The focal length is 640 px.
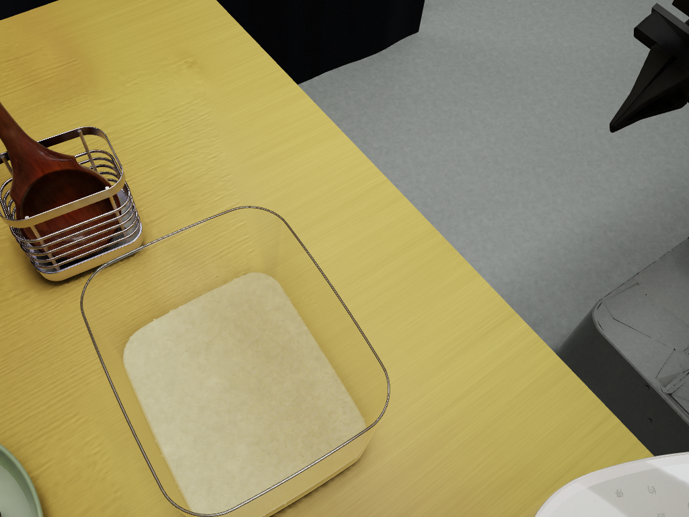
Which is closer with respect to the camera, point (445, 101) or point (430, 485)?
point (430, 485)

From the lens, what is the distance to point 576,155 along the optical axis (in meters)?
1.705

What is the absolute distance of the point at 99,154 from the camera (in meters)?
0.662

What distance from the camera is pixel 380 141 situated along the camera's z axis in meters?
1.685

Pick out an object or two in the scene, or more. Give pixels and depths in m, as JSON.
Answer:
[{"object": "silver wire basket", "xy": [54, 269], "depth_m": 0.573}, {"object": "clear box", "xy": [220, 236], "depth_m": 0.509}]

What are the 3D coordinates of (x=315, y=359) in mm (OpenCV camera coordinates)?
(-25, 85, 540)

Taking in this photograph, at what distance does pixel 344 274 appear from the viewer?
605 millimetres

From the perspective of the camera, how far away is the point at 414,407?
0.540 m

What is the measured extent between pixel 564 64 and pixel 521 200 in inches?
21.74

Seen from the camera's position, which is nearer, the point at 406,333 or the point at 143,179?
the point at 406,333

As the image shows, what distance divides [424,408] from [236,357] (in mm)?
164

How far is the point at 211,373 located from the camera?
530mm

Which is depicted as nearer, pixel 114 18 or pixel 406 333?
pixel 406 333

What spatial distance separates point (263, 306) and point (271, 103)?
0.268m

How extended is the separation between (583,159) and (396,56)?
1.984 ft

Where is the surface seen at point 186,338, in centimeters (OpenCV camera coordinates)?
(-13.4, 6.7, 54.2)

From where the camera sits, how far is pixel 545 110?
5.869ft

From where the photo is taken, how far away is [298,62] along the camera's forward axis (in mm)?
1710
